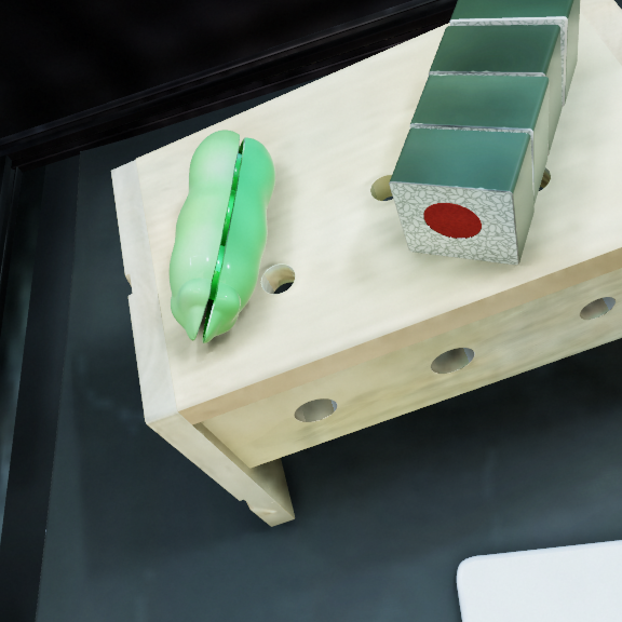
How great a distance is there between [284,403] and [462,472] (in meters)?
0.112

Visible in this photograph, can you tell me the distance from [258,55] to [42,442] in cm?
28.4

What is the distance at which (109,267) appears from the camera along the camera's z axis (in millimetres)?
476

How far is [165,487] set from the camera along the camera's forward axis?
38.4 centimetres

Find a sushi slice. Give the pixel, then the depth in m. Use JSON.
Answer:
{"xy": [481, 43], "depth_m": 0.248}

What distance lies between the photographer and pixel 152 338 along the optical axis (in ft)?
0.892

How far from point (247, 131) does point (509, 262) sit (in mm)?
126

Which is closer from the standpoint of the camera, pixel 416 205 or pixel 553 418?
pixel 416 205

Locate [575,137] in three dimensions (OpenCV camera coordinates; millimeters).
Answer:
(89, -58, 265)

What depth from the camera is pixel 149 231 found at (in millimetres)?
301

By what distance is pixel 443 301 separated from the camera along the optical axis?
0.246 meters

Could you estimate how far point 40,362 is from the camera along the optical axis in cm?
45.3

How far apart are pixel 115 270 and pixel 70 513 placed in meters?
0.156

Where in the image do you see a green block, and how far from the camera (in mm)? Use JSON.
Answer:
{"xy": [470, 211], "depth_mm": 229}

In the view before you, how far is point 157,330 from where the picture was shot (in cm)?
27.3

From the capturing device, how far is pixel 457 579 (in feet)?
1.041

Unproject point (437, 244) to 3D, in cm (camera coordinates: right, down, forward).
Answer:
(4.1, -2.1, 25.0)

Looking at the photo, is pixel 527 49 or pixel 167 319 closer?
pixel 527 49

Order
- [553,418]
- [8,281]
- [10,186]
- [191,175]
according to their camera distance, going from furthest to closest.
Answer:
[10,186] > [8,281] > [553,418] > [191,175]
